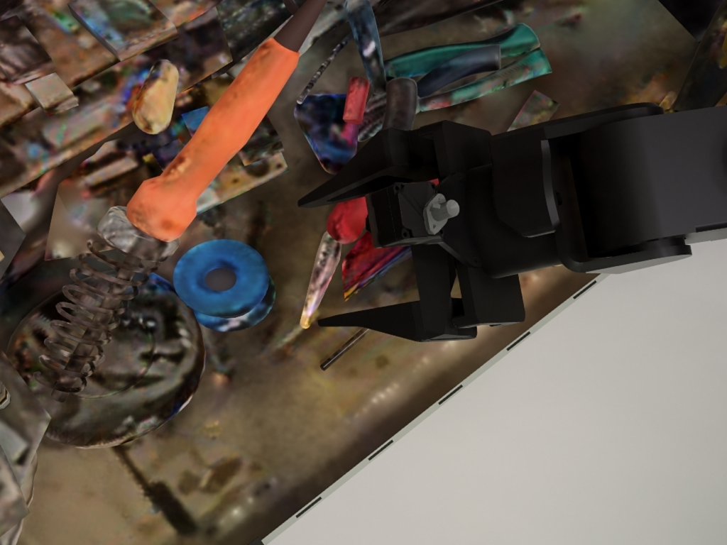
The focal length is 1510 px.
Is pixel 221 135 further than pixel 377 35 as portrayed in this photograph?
No

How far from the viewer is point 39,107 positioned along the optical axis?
0.797 metres

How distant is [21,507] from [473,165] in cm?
27.9

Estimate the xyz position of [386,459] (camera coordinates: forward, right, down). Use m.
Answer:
(0.780, 0.012, 0.096)

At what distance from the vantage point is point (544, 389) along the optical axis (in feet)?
2.607

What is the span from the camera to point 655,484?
2.542ft

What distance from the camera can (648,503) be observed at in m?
0.771

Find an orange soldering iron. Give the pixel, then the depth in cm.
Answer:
[238,110], 71.6 cm

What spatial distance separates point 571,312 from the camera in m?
0.811

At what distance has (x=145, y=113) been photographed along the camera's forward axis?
0.795 m

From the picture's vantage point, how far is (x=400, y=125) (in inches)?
33.82

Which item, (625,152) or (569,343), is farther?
(569,343)

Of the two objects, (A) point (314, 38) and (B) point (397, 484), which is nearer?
(B) point (397, 484)

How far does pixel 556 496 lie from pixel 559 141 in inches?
7.17

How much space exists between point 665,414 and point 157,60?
329mm

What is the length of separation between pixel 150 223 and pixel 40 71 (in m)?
0.103

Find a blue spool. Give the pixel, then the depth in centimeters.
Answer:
[242, 282], 83.1 centimeters

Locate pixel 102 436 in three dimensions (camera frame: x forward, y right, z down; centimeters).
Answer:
(82.5, -14.2, 9.0)

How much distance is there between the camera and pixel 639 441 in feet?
2.571
